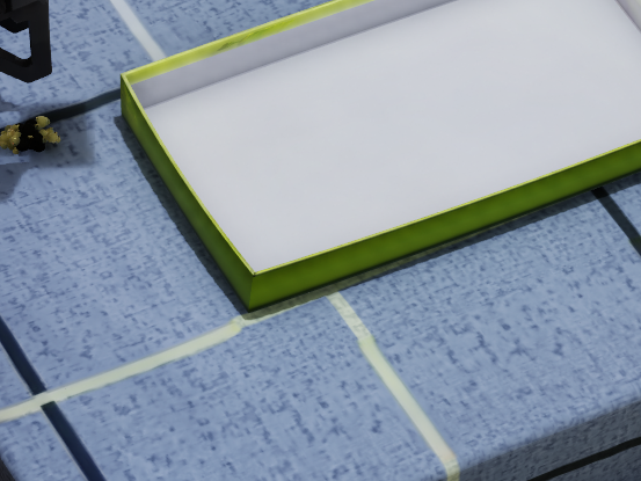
> Next, the distance between the open box near [502, 116] and the beaded accessory near [16, 143]. Measure in metres.
0.26 m.
> Need depth of the beaded accessory near [16, 143] from the camera. Measure in metres.
2.30 m.
> For this image, determine the depth of the open box near [502, 116]. Measure in metres.
2.34 m.
> Give me the depth of the spot at pixel [35, 107]. Measure in metres.
2.33 m.
> If I drew a straight line from the spot at pixel [35, 107] to the spot at pixel [599, 225], how long would it be? Measure in metres.
0.30 m.
> Along the viewing direction, how far away is the spot at pixel [527, 146]? Measure in metres.
2.32 m.
> Please verify whether the lens is less than 1 m from the spot at pixel [599, 225]. Answer yes or no.
No.
> 6 m: is the spot at pixel [135, 281] farther than that from the camera? Answer yes or no.
No.
